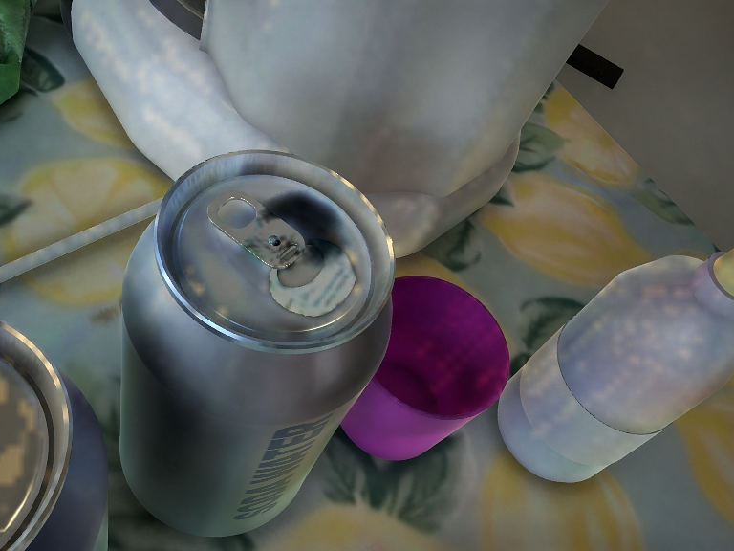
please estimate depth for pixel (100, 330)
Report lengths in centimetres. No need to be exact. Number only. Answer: 27
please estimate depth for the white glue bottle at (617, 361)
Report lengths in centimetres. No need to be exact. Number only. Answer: 22
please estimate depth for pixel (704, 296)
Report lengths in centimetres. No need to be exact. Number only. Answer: 21
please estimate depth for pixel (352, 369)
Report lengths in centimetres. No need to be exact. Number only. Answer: 16
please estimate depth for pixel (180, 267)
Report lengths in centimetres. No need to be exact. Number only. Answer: 15
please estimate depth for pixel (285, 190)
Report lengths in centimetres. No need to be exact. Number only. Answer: 17
